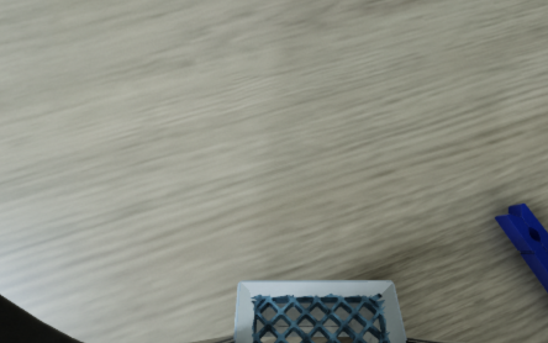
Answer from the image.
Q1. Guess how far the white crate at (347,304) is from the lens. Answer in a sentence.
A1. The white crate at (347,304) lies at roughly 3.3 inches from the camera.

Q2. Could you estimate how much farther the surface at (525,61) is from the camera than the surface at (159,333)? Answer in a sentence.
A2. Taking the surface at (159,333) as the reference, the surface at (525,61) is farther away by 1.1 inches.

Q3. Depth comparison between the surface at (95,323) and the surface at (428,94): which is farther? Answer in a sentence.
A3. In this photo, of the surface at (95,323) and the surface at (428,94), the more distant one is the surface at (428,94).

